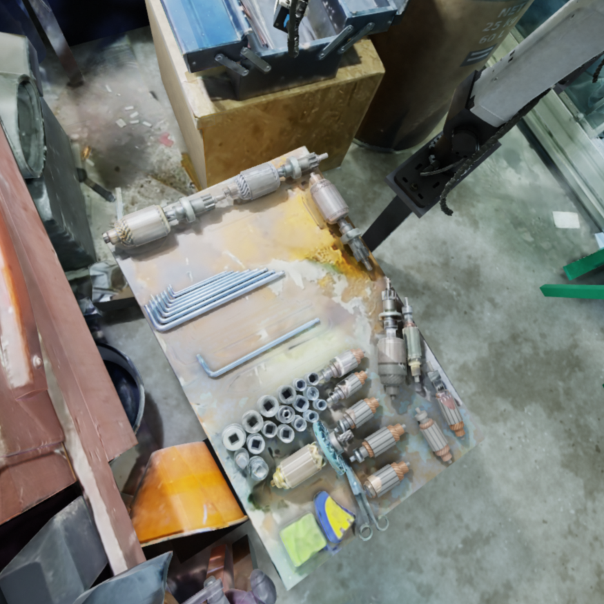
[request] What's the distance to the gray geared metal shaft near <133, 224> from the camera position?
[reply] 69.6 cm
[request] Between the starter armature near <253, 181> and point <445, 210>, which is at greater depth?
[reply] the starter armature near <253, 181>
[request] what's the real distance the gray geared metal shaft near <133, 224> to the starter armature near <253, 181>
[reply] 20.4 cm
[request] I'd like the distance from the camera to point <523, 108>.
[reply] 52.1 cm
